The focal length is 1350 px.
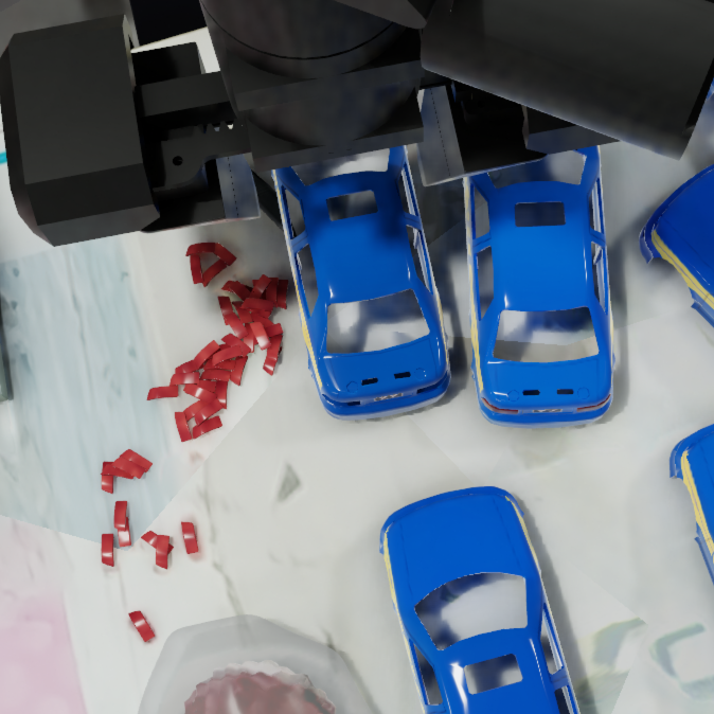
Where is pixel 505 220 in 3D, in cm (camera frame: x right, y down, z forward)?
(5.2, -4.7, 46.7)

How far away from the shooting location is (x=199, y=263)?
510mm

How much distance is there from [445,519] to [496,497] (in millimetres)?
19

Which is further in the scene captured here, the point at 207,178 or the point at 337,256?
the point at 337,256

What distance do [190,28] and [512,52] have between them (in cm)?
89.0

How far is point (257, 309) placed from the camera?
502 mm

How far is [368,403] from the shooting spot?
0.477 meters

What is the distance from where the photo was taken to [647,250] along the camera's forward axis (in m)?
0.495

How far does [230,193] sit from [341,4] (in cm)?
13.0

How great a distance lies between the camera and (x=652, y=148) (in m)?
0.288

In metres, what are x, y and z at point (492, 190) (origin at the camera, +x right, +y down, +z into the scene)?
(0.048, -0.059, 0.473)

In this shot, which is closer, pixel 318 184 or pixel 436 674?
pixel 436 674

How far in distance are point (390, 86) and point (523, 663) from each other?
0.190m

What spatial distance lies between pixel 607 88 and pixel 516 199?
195 mm

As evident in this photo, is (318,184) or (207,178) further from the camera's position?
(318,184)

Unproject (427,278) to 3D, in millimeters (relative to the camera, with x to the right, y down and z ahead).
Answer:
(26, -29, 496)

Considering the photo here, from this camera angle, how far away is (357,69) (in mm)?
331

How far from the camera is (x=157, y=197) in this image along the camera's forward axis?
0.403 m

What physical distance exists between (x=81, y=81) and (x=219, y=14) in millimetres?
82

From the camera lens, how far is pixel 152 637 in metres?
0.478

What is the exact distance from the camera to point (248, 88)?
331mm
